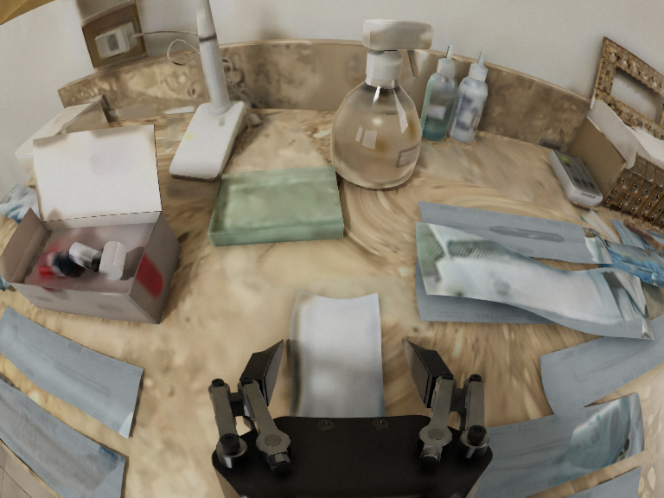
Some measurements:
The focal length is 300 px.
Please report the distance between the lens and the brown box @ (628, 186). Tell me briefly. That's 249 mm.
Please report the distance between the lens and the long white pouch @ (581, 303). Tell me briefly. Roughly 191 mm.
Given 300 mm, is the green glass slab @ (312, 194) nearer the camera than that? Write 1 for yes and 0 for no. 1
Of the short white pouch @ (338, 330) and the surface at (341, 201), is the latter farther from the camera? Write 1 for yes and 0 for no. 1
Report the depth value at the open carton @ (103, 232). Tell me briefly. Around 205 mm.
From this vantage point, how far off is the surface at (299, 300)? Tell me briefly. The surface at (299, 300) sits about 209 mm away.
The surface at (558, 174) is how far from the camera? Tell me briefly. Around 316 mm.
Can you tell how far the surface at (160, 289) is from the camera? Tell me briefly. Looks like 199 mm.
